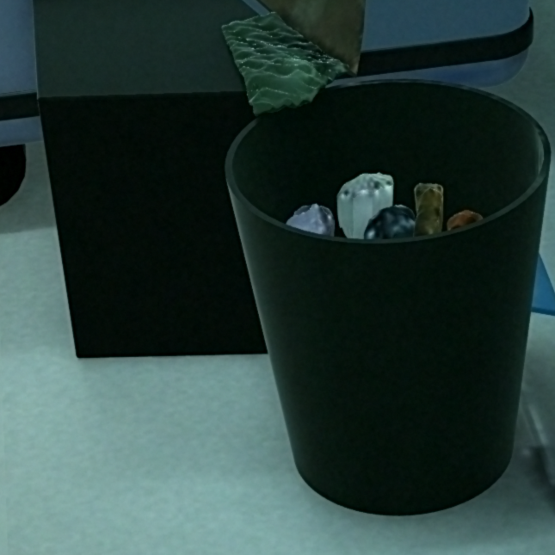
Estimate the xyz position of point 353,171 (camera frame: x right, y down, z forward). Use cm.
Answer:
(6.7, -9.4, 195.3)

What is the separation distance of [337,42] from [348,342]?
327 mm

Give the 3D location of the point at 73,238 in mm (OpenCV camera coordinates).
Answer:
(-189, -36, 2051)

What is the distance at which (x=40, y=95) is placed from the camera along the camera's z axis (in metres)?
1.98

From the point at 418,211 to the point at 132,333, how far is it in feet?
1.17

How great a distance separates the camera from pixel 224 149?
6.520 ft

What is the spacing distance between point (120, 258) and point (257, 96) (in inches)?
10.18

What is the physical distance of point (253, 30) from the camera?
79.73 inches

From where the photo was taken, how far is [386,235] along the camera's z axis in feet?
6.20

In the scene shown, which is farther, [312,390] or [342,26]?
[342,26]

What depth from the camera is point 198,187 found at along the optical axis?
2.01m

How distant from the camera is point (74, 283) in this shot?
2.08 m

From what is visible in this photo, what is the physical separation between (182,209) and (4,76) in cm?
29.8

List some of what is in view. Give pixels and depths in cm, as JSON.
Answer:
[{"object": "black bin", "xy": [428, 271], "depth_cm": 172.1}]

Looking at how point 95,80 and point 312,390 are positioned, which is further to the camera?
point 95,80

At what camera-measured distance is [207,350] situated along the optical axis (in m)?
2.11

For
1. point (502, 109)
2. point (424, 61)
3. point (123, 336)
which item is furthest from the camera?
point (424, 61)

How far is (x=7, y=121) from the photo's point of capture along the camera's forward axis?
224.1cm
